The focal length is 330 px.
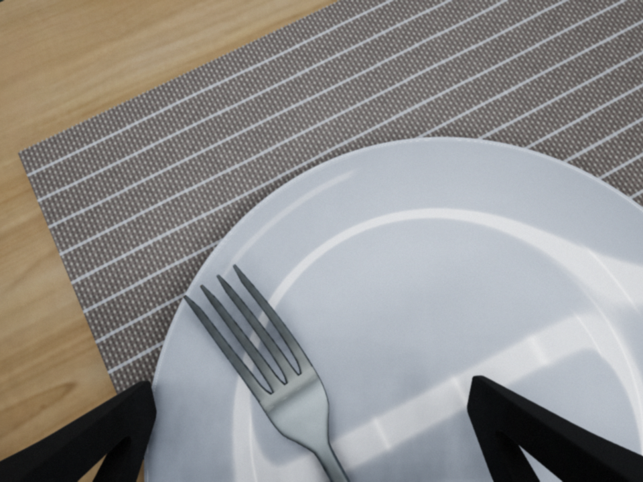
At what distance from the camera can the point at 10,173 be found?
5.29 inches

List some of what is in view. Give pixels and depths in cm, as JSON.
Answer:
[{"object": "silver fork", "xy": [304, 407], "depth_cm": 11.7}]

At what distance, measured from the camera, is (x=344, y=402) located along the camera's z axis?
121mm

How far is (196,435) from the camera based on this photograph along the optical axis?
0.360 ft

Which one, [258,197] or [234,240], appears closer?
[234,240]

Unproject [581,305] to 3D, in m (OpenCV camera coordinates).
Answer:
(0.097, 0.024, 0.131)

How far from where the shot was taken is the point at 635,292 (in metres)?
0.127

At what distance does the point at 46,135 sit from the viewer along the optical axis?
0.453 feet

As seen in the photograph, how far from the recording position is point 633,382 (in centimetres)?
12.6

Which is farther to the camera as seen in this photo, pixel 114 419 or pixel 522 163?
pixel 522 163

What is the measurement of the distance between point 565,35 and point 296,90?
0.124 meters

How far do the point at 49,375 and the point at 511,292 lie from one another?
0.181 m

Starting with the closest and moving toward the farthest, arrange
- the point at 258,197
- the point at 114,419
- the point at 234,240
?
the point at 114,419 < the point at 234,240 < the point at 258,197

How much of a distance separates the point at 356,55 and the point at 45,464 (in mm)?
168

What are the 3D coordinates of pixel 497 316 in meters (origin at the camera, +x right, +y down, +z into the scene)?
(0.066, 0.028, 0.129)

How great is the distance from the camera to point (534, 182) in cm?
12.8

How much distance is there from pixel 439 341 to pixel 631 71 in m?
0.148

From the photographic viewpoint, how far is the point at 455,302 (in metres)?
0.129
